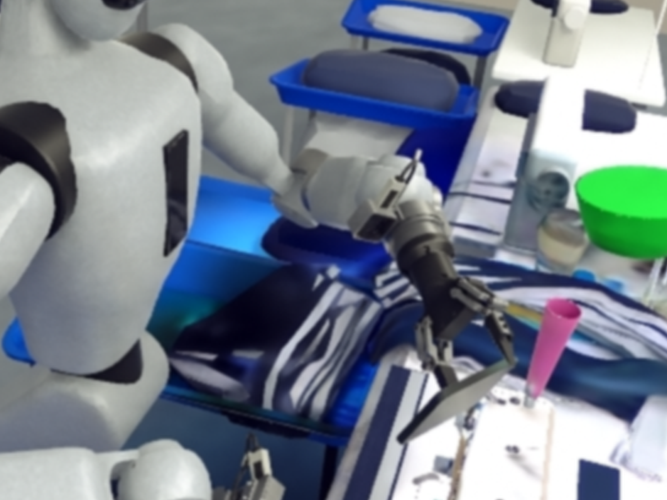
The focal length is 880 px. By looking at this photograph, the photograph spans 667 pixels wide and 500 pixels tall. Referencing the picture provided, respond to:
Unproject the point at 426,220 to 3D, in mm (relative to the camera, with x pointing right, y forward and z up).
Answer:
(108, 1028, 34)

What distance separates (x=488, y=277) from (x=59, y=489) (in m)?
1.030

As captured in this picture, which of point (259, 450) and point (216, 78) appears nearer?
point (259, 450)

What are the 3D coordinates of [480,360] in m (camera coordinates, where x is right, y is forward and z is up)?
(0.243, 1.463, -0.184)

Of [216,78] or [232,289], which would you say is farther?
[232,289]

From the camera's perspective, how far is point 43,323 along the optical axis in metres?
1.026

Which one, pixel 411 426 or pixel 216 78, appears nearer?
pixel 411 426

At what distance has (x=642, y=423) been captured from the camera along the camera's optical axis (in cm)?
136.7

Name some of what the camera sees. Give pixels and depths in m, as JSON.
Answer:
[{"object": "bright green tapered disc", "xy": [649, 201], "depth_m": 1.529}, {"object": "dark rectangular slab", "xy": [460, 397], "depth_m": 0.834}]

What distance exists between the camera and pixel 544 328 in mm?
988

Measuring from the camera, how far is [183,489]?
0.849 m

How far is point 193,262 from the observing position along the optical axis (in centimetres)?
198.8

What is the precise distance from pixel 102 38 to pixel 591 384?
37.17 inches

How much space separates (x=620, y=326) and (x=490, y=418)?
612mm

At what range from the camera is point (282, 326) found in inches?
71.88

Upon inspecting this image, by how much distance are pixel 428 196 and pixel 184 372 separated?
79.9 centimetres

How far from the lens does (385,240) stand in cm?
104.1

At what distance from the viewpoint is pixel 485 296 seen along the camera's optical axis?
920 millimetres
